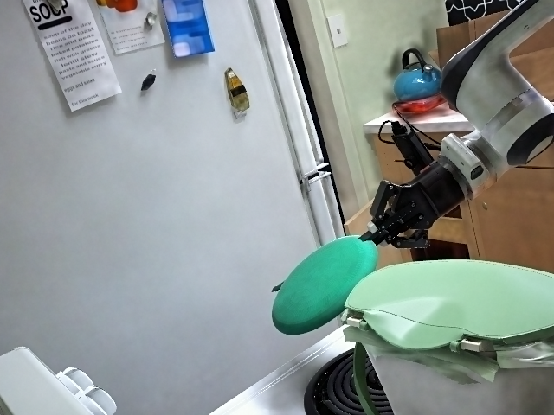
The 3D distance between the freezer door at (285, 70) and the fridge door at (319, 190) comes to 10 inches.
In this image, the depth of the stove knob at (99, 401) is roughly 29 inches.
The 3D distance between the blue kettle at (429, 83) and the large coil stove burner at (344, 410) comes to 71 inches.
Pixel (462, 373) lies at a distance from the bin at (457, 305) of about 3 inches.
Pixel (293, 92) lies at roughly 51 inches from the camera.
